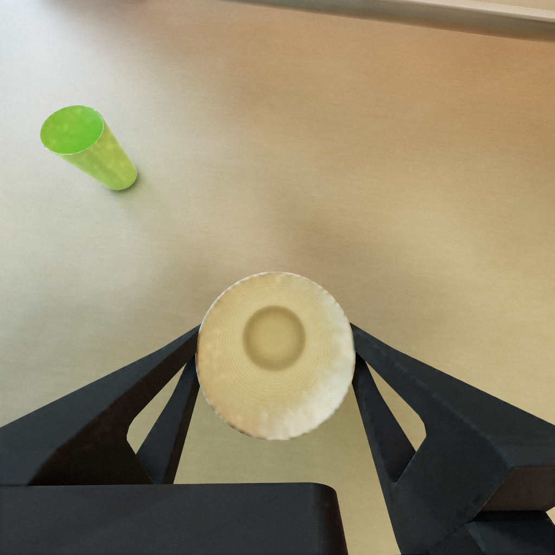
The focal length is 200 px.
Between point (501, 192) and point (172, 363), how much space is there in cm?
52.7

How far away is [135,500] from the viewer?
1.28 inches

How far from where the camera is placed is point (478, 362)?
0.28 meters

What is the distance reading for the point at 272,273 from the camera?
0.347 feet

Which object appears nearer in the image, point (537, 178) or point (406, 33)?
point (537, 178)

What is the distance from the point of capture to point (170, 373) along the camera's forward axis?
0.247 feet

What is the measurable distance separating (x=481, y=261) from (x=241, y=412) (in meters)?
0.41

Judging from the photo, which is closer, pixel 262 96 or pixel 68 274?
pixel 68 274

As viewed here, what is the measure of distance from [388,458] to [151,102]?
563 millimetres

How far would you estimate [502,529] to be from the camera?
44 millimetres

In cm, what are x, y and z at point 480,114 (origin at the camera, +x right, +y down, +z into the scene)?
(38.2, -30.6, 38.2)

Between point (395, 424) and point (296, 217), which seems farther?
point (296, 217)

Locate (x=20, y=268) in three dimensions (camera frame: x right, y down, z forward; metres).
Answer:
(-0.378, -0.014, 0.300)

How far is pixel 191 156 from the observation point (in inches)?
13.77

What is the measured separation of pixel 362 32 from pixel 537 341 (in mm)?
649

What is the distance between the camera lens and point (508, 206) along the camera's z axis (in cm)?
33.9

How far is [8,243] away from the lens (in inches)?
12.13
